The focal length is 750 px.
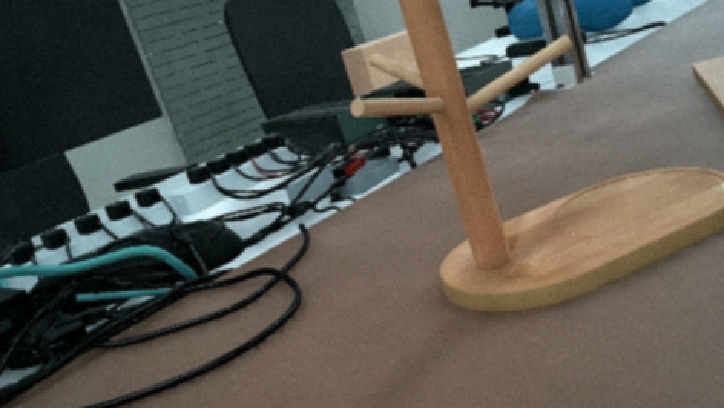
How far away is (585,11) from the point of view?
61.78 inches

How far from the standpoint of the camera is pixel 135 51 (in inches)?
47.63

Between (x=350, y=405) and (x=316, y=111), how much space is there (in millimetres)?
922

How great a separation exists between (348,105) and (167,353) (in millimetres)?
724

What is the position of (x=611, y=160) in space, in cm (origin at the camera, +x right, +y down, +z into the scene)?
(23.1, -4.1, 67.9)

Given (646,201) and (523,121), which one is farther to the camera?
(523,121)

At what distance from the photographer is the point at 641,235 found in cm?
45.9

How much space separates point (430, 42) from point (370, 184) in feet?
1.48

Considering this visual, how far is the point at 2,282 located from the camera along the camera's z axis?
2.870 ft

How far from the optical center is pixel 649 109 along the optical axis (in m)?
0.81

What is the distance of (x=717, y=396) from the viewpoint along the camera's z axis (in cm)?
31.3

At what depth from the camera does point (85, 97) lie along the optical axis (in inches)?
45.34

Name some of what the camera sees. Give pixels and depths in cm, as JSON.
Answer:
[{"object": "wooden rack", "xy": [505, 275], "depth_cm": 46.9}, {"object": "desk cables", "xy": [148, 338], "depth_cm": 60.5}]

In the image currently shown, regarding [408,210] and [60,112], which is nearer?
[408,210]

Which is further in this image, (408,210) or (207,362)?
(408,210)

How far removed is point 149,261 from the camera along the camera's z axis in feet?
2.50

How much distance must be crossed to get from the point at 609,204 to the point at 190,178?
2.325 ft

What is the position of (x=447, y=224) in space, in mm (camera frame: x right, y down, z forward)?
(75, 18, 651)
